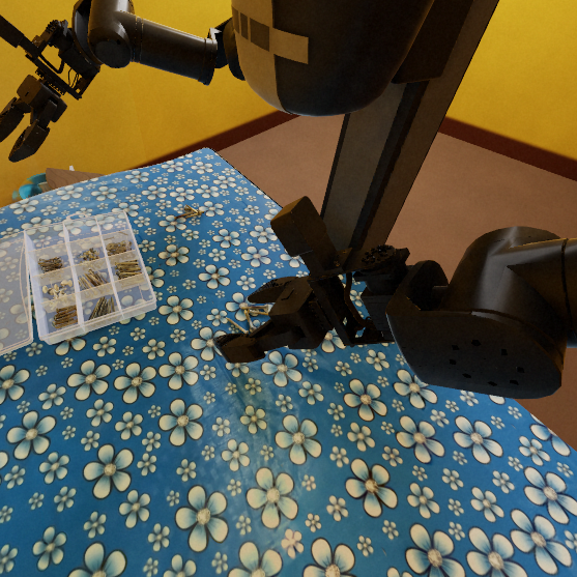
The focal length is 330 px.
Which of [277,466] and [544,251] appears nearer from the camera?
[544,251]

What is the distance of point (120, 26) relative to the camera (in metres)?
0.53

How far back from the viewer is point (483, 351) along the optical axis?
9.23 inches

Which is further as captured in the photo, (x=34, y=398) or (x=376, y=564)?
(x=34, y=398)

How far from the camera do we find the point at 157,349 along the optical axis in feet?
1.66

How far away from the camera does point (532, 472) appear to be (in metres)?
0.48

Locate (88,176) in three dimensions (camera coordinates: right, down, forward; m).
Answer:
(-0.945, -0.525, 1.401)

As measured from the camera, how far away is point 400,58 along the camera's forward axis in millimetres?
375

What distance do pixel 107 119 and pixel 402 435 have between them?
188.7 centimetres

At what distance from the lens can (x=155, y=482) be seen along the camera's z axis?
15.62 inches

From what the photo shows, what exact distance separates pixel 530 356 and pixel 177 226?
25.35 inches

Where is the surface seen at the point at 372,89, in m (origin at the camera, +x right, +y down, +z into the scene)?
(0.096, -0.239, 0.396)

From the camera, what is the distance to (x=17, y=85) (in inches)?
47.11

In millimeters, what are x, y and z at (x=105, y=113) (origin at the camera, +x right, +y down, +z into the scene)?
(-953, -902, 1536)

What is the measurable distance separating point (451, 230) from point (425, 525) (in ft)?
6.14

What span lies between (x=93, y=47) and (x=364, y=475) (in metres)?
0.81

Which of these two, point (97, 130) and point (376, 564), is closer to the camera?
point (376, 564)

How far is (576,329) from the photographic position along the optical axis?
23.2 cm

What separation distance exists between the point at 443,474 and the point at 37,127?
0.86 meters

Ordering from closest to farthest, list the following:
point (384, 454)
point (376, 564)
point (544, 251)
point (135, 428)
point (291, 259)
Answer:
point (544, 251) → point (376, 564) → point (135, 428) → point (384, 454) → point (291, 259)

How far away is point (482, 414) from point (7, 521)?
62.6 cm

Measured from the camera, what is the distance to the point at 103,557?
0.35m

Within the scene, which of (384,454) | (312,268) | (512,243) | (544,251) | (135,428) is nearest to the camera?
(544,251)
